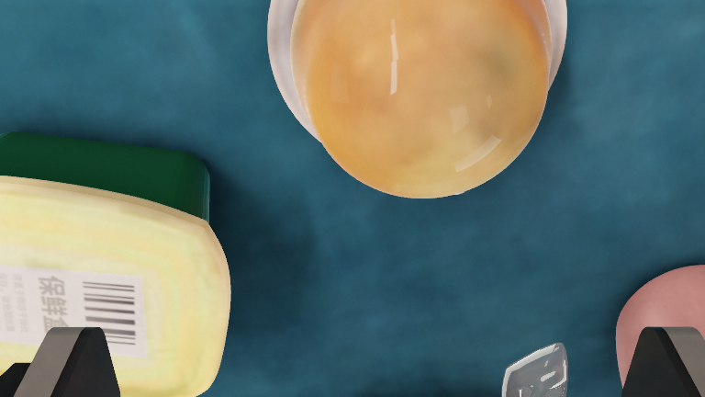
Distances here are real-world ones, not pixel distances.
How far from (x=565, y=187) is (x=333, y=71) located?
10.8 centimetres

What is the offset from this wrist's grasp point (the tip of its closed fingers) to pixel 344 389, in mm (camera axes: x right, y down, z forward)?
(-6, 56, 170)

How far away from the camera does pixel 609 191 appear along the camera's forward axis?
0.775ft

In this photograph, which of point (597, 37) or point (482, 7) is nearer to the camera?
point (482, 7)

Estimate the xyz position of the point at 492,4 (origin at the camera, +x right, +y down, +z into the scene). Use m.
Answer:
(0.032, -0.044, 0.157)

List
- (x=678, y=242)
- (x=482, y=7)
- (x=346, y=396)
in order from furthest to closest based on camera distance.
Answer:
(x=346, y=396)
(x=678, y=242)
(x=482, y=7)

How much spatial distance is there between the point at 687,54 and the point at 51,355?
19.4 centimetres

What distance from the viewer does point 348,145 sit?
171 mm

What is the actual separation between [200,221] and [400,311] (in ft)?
0.350

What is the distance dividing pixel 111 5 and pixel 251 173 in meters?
0.068

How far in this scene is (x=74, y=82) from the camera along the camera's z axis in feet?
0.706

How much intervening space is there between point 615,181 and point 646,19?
56 mm

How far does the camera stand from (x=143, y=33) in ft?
0.679

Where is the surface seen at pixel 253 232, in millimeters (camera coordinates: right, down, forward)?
(-35, 12, 246)

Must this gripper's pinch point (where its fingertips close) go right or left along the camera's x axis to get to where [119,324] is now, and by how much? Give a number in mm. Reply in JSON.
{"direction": "left", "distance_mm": 71}

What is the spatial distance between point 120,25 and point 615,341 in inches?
8.48

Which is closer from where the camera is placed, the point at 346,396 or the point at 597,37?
the point at 597,37

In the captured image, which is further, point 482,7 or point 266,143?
point 266,143

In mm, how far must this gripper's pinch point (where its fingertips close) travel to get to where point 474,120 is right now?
66

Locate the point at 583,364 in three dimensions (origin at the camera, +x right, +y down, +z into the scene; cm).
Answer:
(9.4, 6.7, 28.1)

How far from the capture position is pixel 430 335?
0.272m

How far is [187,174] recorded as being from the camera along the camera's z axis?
0.692 ft

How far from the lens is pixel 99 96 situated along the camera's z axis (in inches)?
8.58

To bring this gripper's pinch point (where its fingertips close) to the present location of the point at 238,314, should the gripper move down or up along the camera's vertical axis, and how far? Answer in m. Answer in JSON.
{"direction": "down", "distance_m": 0.021}

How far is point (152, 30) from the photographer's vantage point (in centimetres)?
20.6

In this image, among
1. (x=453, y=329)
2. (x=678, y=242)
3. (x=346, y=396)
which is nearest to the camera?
(x=678, y=242)

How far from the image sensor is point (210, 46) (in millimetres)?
209
